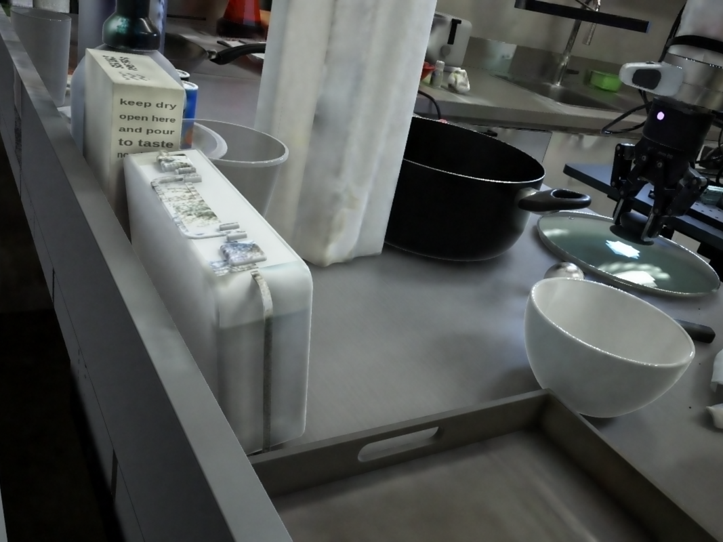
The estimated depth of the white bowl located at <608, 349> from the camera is 56.0 centimeters.
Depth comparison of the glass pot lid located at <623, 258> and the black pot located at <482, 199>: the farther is the glass pot lid.
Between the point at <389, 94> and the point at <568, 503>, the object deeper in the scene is the point at <389, 94>.
